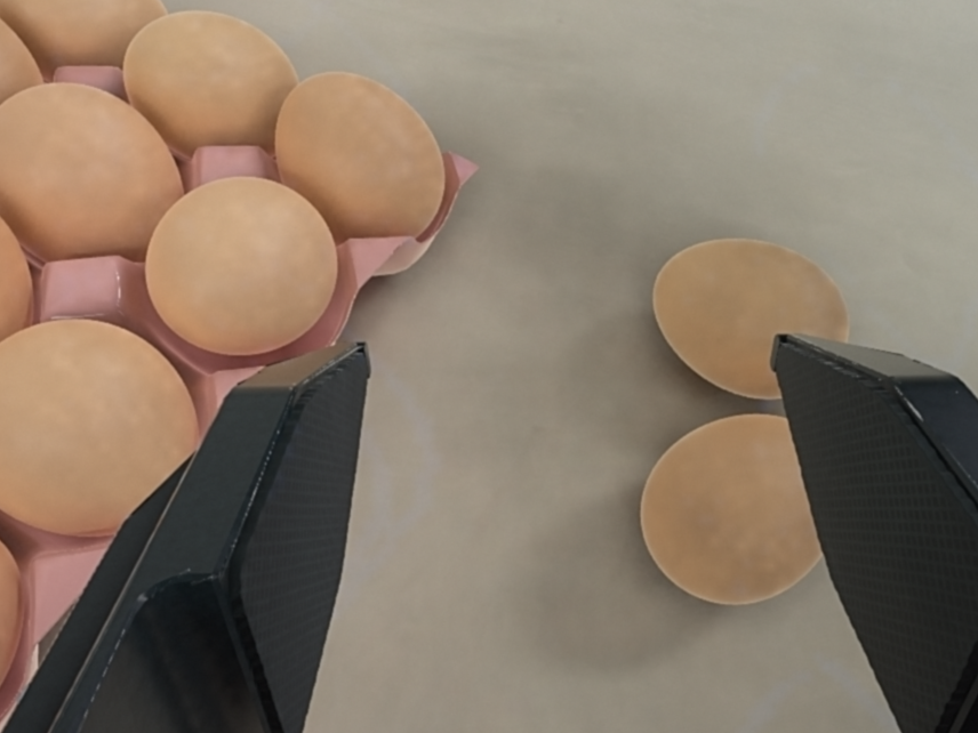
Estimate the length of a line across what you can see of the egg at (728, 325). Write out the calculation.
Actual span ≈ 4.2 cm
Edges: (685, 362), (808, 259)
Span in pixels = sqrt((808 - 685)^2 + (362 - 259)^2) = 160 px
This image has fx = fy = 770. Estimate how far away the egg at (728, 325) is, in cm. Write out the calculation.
Distance from the camera = focal length * actual span / span in pixels = 770 * 4.2 / 160 = 20.2 cm
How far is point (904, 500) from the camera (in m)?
0.073
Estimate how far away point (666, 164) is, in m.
0.276
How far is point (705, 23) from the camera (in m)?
0.323
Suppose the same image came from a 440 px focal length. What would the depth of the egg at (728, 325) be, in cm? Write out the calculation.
Distance from the camera = focal length * actual span / span in pixels = 440 * 4.2 / 160 = 11.6 cm
